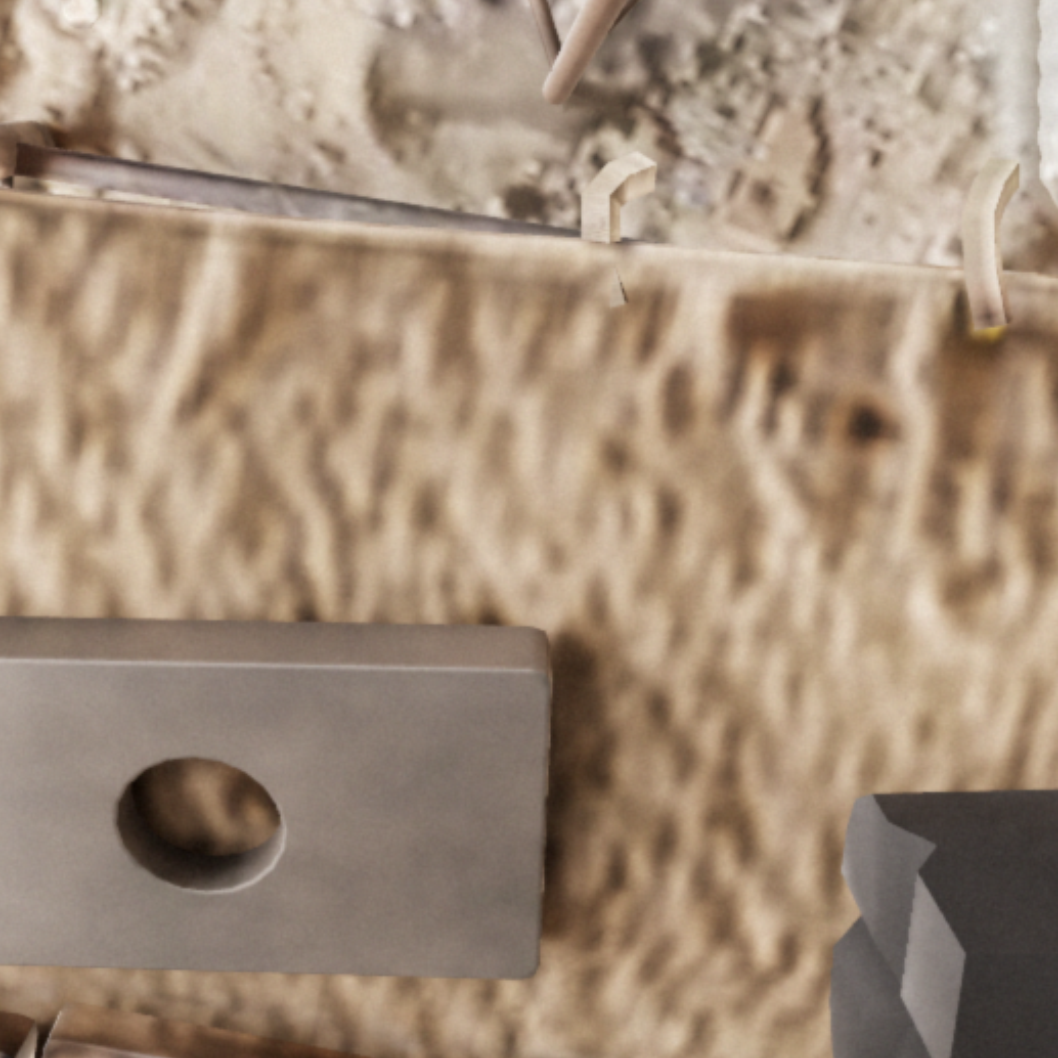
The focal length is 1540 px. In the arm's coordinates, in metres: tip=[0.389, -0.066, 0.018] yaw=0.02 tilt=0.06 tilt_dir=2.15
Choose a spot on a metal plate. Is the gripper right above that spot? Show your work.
Metal plate: pixel (357, 766)
Going straight down, the gripper lands at: (344, 789)
Error right in the picture: about 0.000 m
Error up in the picture: about 0.002 m
Picture right, in the arm's axes = (cos(yaw), sin(yaw)) = (cos(0.02), sin(0.02)) = (1.000, 0.020)
Picture up, in the arm's axes = (-sin(yaw), cos(yaw)) = (-0.020, 1.000)
Move = error right * picture right + error up * picture up = 0.000 * (1.000, 0.020) + 0.002 * (-0.020, 1.000) = (0.000, 0.002) m
New position = tip + move = (0.389, -0.066) + (0.000, 0.002) = (0.389, -0.064) m
Distance to move = sqrt(0.000^2 + 0.002^2) = 0.002 m
Lined up (within 0.02 m)? 0.002 < 0.02, so yes
